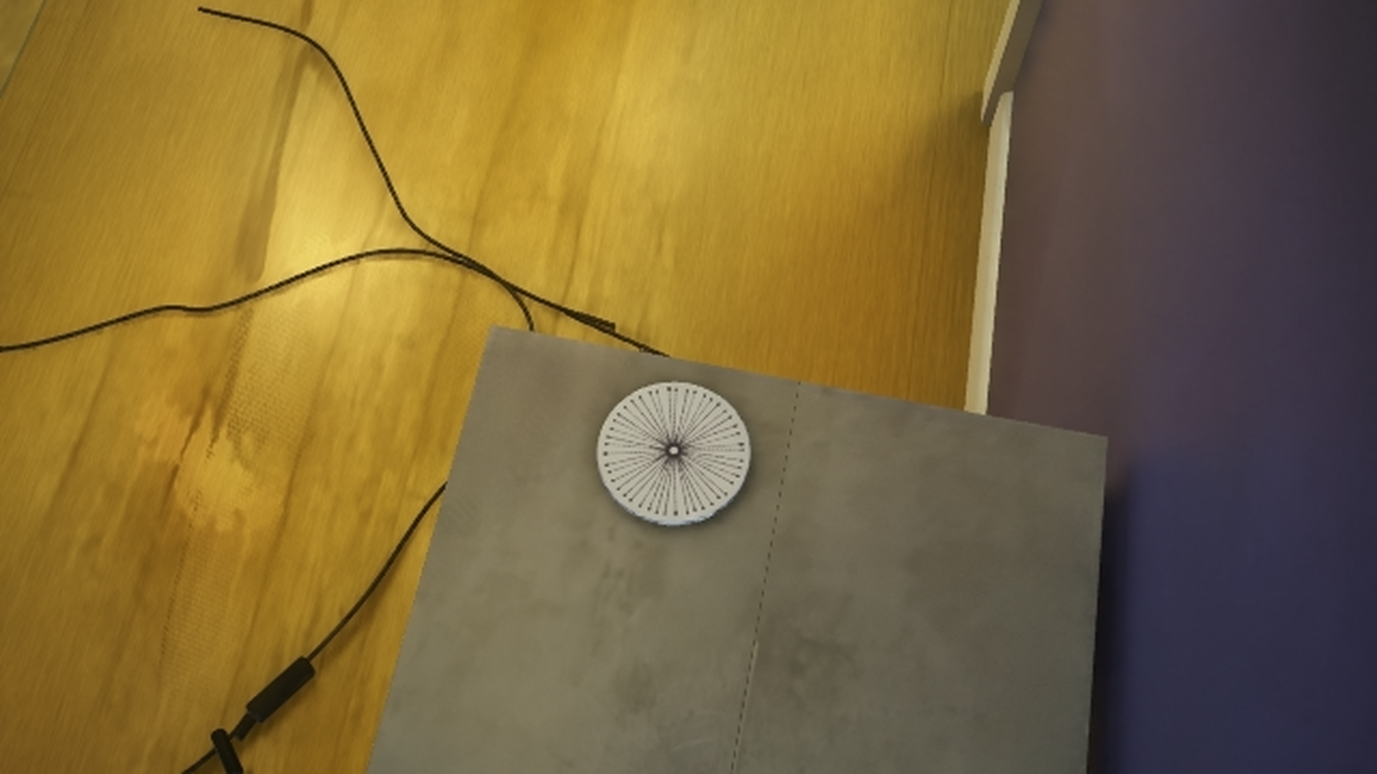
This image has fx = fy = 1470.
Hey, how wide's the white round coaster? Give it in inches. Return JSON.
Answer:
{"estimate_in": 4.1}
